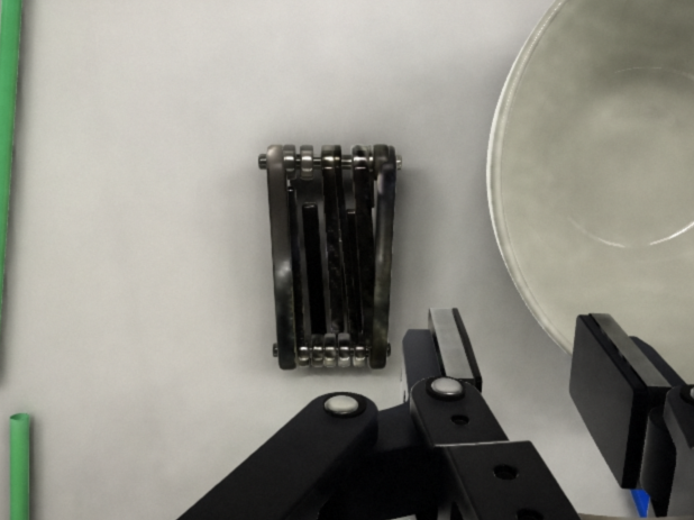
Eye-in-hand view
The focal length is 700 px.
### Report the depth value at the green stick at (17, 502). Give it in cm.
Its depth is about 29.5 centimeters.

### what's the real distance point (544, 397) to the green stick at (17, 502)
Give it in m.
About 0.228 meters.

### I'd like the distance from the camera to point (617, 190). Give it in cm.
28.4 centimeters.

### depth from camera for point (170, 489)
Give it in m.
I'd estimate 0.305 meters.

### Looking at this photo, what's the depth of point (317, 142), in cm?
Looks like 28.5 centimeters.

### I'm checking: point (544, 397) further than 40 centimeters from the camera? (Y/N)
N

